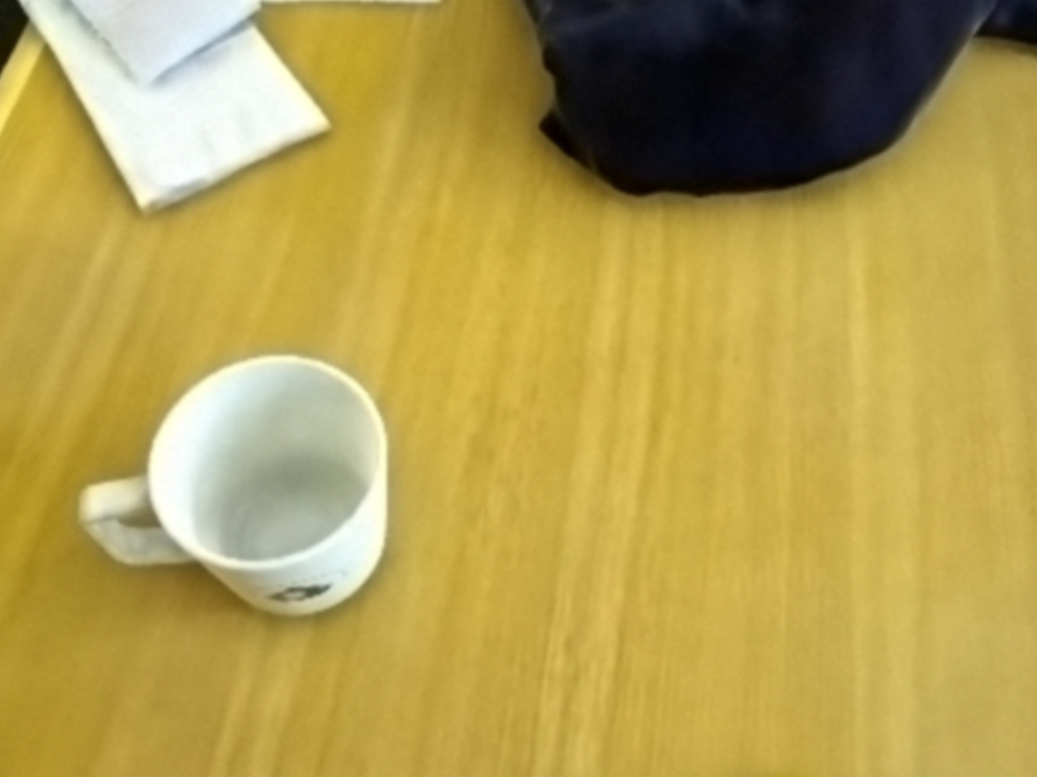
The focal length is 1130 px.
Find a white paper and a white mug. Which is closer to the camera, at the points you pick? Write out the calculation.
White paper: at (196, 101), depth ~ 66.8 cm
White mug: at (290, 475), depth ~ 54.1 cm
Compare the depths: 54.1 < 66.8
Closer to the camera: white mug
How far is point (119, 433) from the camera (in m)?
0.56
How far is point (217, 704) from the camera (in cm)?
49.3
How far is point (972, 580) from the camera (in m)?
0.53
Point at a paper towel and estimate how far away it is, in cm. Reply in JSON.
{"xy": [153, 11], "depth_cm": 68.1}
